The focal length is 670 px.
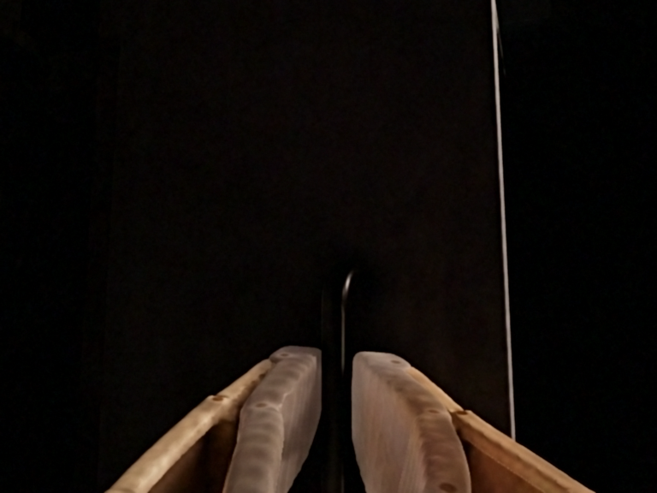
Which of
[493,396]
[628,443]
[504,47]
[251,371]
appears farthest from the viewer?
[628,443]

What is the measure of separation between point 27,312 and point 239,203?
1.850 feet

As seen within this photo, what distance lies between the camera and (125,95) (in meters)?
0.248

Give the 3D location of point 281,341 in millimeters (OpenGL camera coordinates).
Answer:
(-15, -30, -213)

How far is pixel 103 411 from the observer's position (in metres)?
0.230

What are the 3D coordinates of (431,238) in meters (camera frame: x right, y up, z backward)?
(0.031, 0.002, -0.204)

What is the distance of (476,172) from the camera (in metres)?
0.202

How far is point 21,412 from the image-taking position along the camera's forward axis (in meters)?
0.771

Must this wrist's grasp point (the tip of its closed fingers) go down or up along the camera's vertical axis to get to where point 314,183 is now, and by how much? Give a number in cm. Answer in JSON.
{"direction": "up", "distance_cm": 5.5}

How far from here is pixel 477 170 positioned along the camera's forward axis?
0.664ft

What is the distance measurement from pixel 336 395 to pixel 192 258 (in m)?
0.080

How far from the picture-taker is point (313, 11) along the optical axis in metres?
0.229

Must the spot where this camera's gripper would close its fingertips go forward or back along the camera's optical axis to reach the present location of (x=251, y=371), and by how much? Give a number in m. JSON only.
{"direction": "back", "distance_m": 0.028}

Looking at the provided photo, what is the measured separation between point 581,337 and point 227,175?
2.898 ft

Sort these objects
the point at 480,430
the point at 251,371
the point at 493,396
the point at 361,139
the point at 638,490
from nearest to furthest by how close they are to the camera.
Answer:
1. the point at 480,430
2. the point at 251,371
3. the point at 493,396
4. the point at 361,139
5. the point at 638,490

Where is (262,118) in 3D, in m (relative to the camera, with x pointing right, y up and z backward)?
(-0.023, 0.044, -0.229)

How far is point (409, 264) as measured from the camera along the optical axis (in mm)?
204

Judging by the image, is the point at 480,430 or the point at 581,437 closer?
the point at 480,430

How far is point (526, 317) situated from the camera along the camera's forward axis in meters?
1.024

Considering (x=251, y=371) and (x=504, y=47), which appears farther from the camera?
(x=504, y=47)

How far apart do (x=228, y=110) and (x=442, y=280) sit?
0.313 feet

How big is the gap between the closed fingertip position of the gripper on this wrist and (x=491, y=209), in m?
0.065

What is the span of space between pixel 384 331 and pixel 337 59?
0.300 feet

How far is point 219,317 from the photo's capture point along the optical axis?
22.2 centimetres

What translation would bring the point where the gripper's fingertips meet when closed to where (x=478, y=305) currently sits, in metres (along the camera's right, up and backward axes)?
(0.042, 0.018, -0.001)

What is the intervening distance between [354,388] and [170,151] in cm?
11.1

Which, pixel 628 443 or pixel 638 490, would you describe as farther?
pixel 628 443
